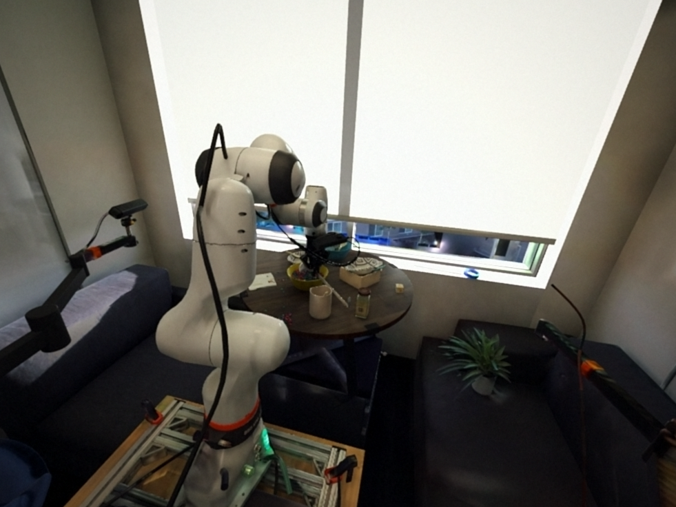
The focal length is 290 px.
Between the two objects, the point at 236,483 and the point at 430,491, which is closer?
the point at 236,483

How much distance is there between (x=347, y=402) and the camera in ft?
4.386

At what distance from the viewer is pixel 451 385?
5.371 feet

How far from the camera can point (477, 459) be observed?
1.267 metres

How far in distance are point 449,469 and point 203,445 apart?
1.124 m

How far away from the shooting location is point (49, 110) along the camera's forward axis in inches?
61.78

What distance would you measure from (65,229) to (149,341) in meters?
0.831

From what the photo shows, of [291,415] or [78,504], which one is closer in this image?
[78,504]

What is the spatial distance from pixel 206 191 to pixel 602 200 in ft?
6.305

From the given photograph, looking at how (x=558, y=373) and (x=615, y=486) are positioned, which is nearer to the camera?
(x=615, y=486)

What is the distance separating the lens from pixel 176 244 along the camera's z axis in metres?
2.262

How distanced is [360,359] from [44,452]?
1.591 meters

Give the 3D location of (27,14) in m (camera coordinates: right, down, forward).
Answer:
(-1.530, -1.178, 1.439)

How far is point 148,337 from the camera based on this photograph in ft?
6.184

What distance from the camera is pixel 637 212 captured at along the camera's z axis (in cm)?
150.2

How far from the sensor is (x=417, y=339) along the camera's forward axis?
210.7 centimetres

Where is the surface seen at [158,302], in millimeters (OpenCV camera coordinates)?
(-1200, 328, 1920)
